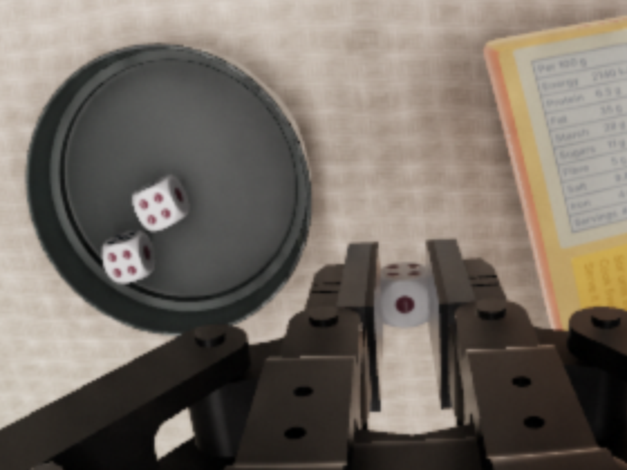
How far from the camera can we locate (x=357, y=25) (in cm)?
18.3

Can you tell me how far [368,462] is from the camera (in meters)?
0.08

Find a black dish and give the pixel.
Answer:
(200,267)

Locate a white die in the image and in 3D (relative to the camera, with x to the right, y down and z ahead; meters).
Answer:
[133,265], at (-0.051, 0.009, 0.195)

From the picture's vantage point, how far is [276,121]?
0.19m

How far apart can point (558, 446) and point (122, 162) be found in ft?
0.52

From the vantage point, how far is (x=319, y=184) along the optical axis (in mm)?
199

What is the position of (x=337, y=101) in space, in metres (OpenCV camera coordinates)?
(0.006, -0.037, 0.191)

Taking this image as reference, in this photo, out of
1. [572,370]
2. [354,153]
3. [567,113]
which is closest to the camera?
[572,370]

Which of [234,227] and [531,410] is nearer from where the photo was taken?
[531,410]

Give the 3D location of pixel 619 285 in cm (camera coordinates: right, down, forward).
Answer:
(8.4, 1.5, 18.1)

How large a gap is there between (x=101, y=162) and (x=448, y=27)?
10.5 centimetres

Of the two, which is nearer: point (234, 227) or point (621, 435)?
point (621, 435)

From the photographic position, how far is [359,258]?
14.4cm

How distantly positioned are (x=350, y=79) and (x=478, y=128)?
38mm

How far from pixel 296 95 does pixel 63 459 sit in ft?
0.42

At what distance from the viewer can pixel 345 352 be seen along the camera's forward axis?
0.10 metres

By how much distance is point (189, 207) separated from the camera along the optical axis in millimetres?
200

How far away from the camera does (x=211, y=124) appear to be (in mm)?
191
